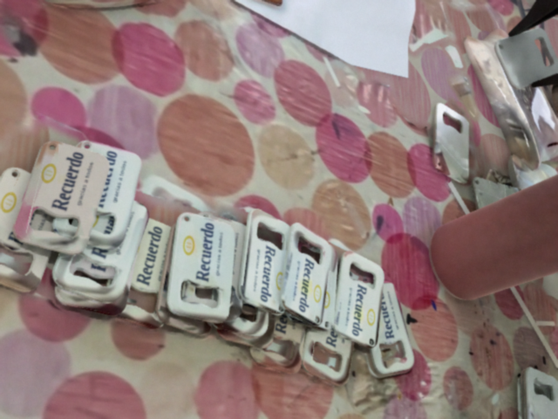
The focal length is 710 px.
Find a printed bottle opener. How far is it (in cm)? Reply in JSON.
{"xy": [194, 239], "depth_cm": 49.0}
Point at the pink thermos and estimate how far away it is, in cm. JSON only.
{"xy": [484, 235], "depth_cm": 59.9}
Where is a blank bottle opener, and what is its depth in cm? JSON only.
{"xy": [517, 49], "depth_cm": 61.0}
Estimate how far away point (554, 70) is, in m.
0.631
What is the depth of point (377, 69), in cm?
70.3
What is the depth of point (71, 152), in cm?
46.3
